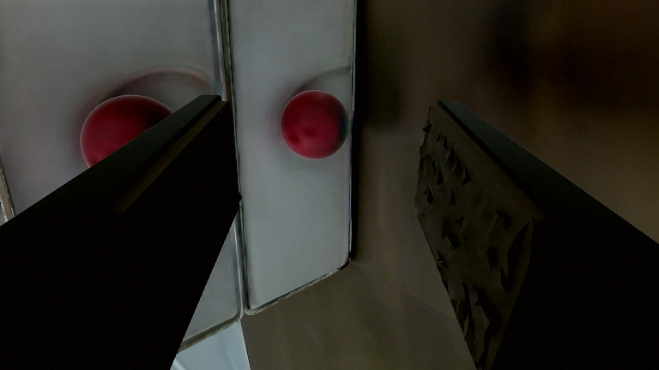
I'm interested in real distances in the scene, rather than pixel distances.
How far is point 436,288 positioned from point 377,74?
112 mm

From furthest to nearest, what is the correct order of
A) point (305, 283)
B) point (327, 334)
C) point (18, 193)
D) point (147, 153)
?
1. point (327, 334)
2. point (305, 283)
3. point (18, 193)
4. point (147, 153)

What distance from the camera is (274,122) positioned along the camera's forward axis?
168 millimetres

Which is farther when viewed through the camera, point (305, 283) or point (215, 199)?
point (305, 283)

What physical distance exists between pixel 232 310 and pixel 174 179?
14.1 centimetres

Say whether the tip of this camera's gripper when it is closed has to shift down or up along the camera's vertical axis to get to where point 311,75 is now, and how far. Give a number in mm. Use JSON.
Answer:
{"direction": "up", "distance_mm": 45}

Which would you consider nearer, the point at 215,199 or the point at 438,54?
the point at 215,199

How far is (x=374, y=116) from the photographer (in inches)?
7.80

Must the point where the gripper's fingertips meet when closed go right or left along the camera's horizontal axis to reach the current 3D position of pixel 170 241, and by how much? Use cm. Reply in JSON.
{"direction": "left", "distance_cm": 2.0}

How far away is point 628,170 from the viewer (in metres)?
0.126

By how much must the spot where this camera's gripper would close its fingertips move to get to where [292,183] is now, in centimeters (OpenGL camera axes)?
(-1.8, -0.5, -10.0)

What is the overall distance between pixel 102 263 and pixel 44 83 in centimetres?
10.3

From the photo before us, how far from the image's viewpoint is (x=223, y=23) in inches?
5.60

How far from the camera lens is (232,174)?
80 mm

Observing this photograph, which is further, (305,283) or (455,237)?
(305,283)

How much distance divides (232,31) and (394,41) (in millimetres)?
76

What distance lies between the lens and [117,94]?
0.125 meters

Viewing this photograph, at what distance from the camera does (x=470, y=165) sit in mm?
54

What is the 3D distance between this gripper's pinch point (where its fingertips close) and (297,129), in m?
0.074

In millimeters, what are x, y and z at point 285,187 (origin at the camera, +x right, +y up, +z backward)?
(-21, -1, -181)

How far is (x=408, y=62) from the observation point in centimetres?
17.7

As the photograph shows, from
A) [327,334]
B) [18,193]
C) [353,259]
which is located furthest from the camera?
[327,334]

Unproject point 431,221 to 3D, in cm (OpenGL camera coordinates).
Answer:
(1.9, -0.7, -7.3)

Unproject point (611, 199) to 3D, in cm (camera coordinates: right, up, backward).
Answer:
(9.7, -0.5, -13.2)

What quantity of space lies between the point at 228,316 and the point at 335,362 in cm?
12.7

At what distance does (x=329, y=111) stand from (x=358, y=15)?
0.069 m

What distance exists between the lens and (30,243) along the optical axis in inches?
1.23
